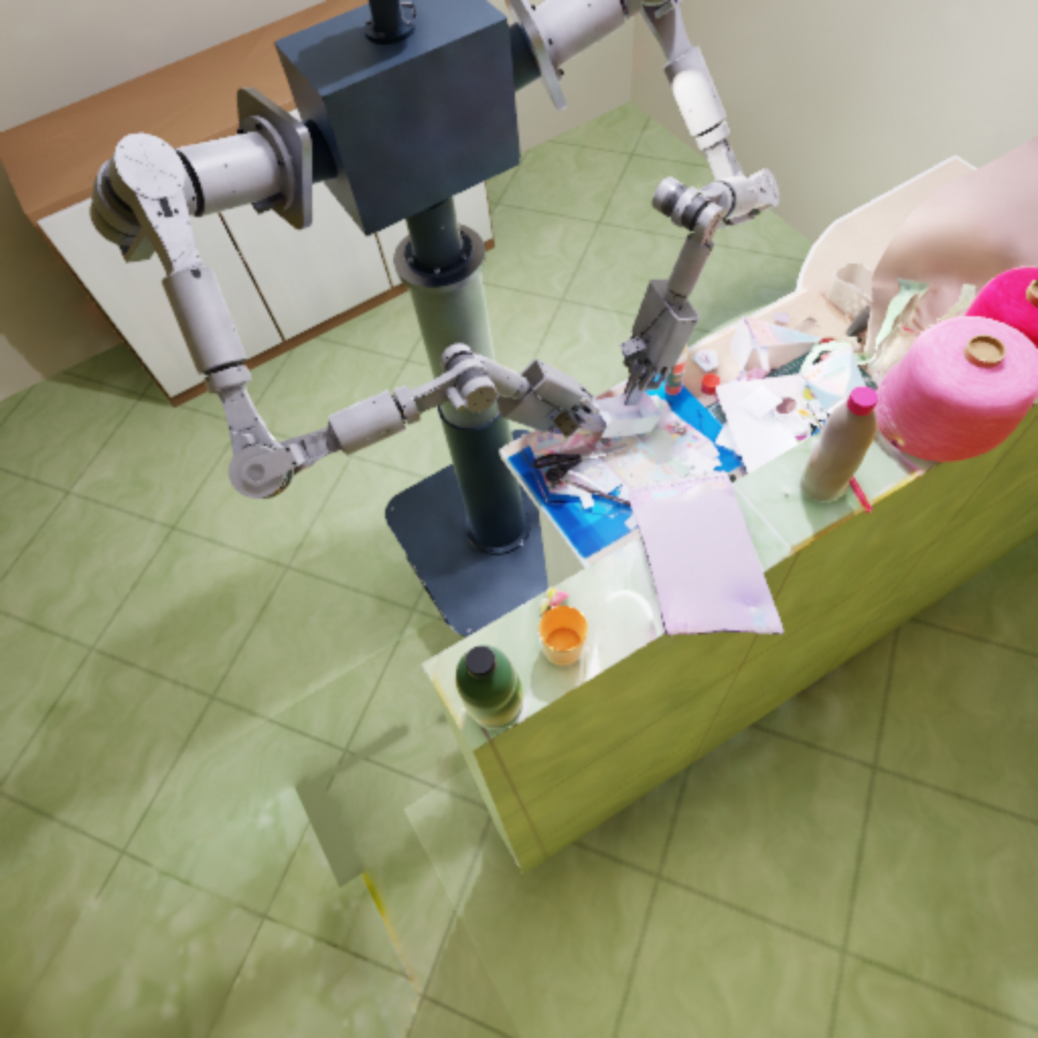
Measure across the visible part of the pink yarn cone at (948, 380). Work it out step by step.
Physical size ≈ 15.9 cm
Endpoints: (912, 344), (1005, 437)
Size in pixels = √((1005 − 912)² + (437 − 344)²) = 132 px
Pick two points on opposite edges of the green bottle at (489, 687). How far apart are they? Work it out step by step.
Physical size ≈ 7.1 cm
Endpoints: (462, 701), (518, 673)
Size in pixels = √((518 − 462)² + (701 − 673)²) = 63 px
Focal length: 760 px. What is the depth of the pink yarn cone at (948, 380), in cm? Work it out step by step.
Depth = focal length × physical size ÷ size in pixels = 760 × 15.9 ÷ 132 = 91.5 cm
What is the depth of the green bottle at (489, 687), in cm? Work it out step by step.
Depth = focal length × physical size ÷ size in pixels = 760 × 7.1 ÷ 63 = 85.7 cm
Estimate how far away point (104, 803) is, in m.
2.135
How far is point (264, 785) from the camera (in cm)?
212.1
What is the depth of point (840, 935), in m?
1.828
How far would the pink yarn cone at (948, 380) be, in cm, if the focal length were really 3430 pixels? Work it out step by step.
Depth = focal length × physical size ÷ size in pixels = 3430 × 15.9 ÷ 132 = 413.2 cm
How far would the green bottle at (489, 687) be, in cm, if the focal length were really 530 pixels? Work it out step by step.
Depth = focal length × physical size ÷ size in pixels = 530 × 7.1 ÷ 63 = 59.7 cm
